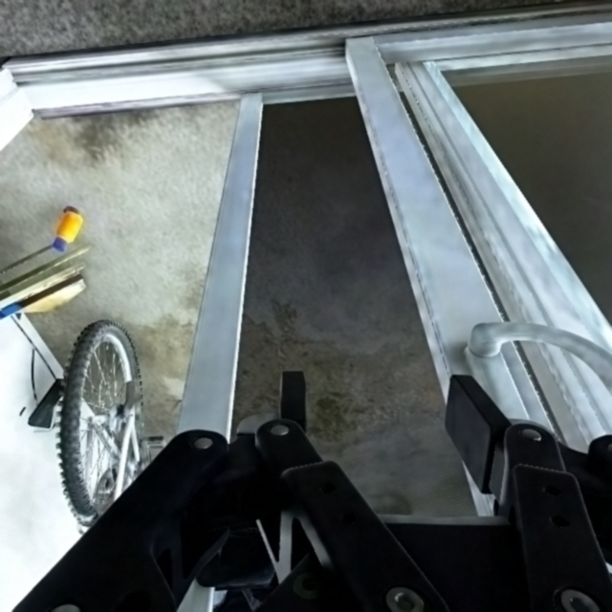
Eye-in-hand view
> Point (x=201, y=422) sits on which side of the fingers, left or right?
left
> Tell the distance of the fingers tips to point (x=446, y=214). Measure in inches.
15 in
> Horizontally speaking, is point (x=470, y=278) right of the tool tip?
yes
> How far into the scene is point (x=470, y=278), counting from the camera (inches)?
17 in
> I need the approach-axis distance from the fingertips to point (x=201, y=422). Measure in inches.
10 in
